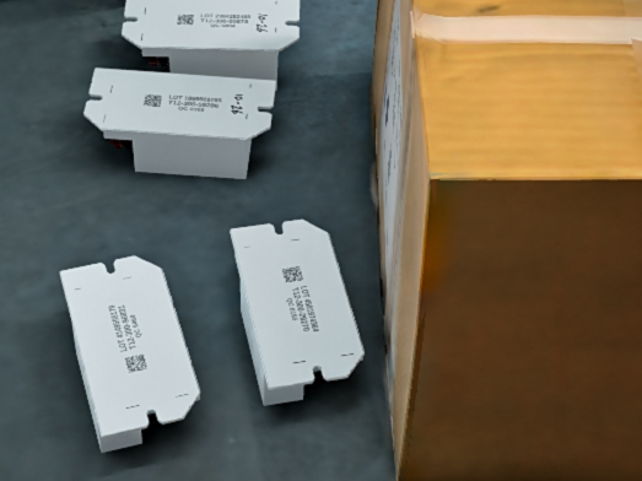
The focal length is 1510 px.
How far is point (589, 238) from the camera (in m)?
0.472
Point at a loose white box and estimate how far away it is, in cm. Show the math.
Position in the image: (312, 293)
Edge pixels: (243, 319), (347, 295)
Span in the image = √((347 − 243)² + (319 − 295)²) = 107 px
True span ≈ 4.5 cm
Distance from the camera = focal length × true span / span in the image = 1510 × 4.5 / 107 = 63.5 cm
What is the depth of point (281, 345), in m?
0.584
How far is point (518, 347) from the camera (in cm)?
51.2
